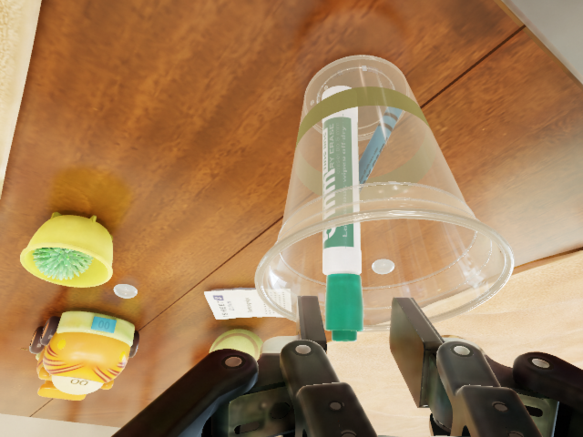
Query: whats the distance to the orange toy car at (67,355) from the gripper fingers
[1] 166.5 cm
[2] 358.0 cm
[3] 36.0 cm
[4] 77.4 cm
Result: 3
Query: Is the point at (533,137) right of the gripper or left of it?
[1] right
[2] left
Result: 1
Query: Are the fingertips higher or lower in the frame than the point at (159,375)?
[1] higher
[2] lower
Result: 1
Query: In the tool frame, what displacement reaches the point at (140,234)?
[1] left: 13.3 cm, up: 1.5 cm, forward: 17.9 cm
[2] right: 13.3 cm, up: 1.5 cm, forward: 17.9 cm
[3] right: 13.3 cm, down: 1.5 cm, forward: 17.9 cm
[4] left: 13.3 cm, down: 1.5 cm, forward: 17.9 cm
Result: 4
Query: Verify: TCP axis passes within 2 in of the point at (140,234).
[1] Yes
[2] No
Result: 2
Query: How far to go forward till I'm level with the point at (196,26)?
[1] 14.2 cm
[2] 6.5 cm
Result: 2
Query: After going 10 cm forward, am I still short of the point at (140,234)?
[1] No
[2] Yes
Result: 2
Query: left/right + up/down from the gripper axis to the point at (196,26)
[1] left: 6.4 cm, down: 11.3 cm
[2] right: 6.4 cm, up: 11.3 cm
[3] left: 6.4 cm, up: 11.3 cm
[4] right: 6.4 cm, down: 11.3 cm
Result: 3
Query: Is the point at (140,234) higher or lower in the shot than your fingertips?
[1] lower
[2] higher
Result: 2
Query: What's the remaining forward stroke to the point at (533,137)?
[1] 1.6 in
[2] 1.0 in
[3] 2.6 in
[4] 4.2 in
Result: 4
